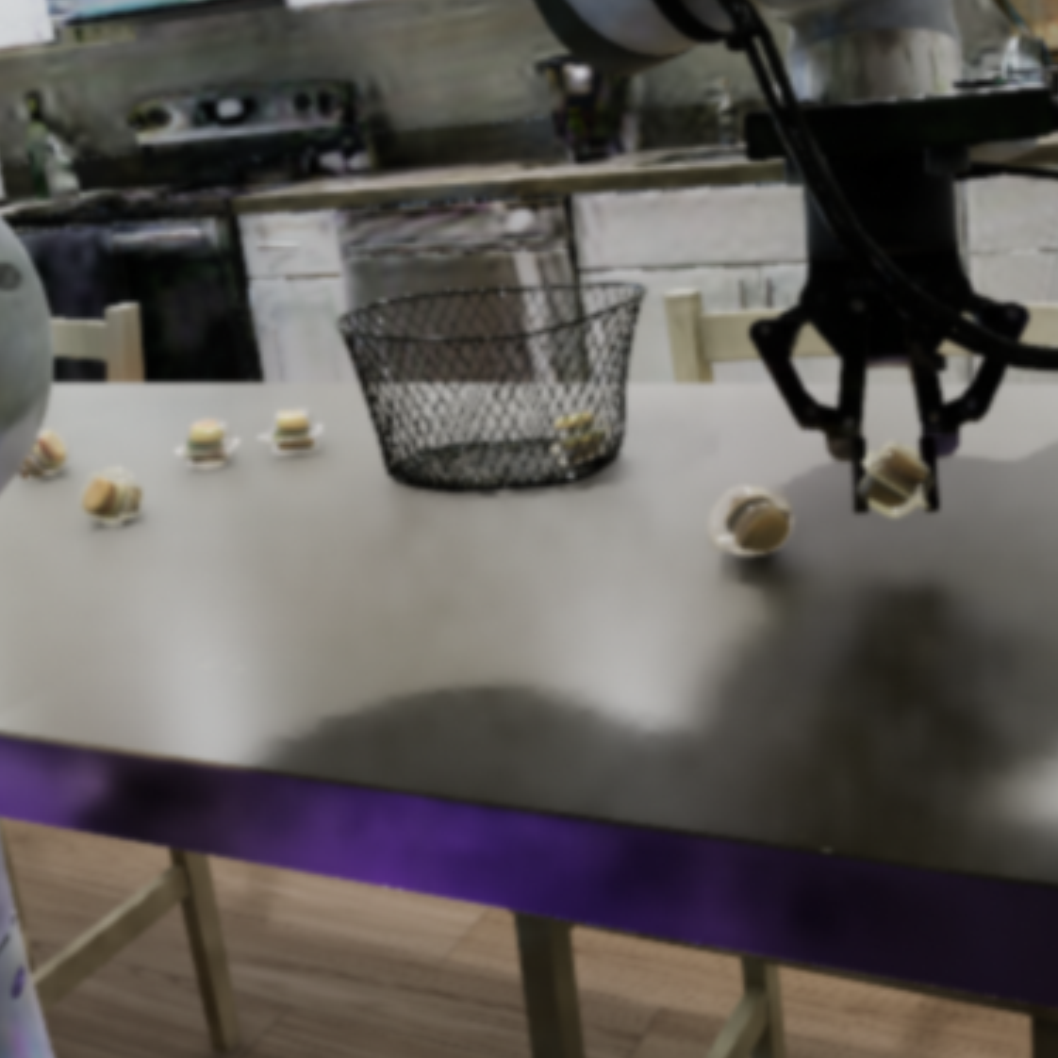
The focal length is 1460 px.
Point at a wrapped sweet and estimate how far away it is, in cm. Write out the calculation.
Pixel: (886, 487)
Endpoints: (891, 517), (899, 444)
Apparent size = sqrt((899 - 891)**2 + (517 - 444)**2) = 73 px
True size ~ 3.6 cm
Distance = focal length * true size / apparent size = 1460 * 3.6 / 73 = 72.0 cm
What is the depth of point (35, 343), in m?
0.360
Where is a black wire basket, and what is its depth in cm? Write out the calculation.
Pixel: (411, 476)
Endpoints: (365, 396), (627, 381)
Apparent size = sqrt((627 - 365)**2 + (396 - 381)**2) = 262 px
True size ~ 16.6 cm
Distance = focal length * true size / apparent size = 1460 * 16.6 / 262 = 92.5 cm
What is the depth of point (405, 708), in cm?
60.6
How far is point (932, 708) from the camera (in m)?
0.556
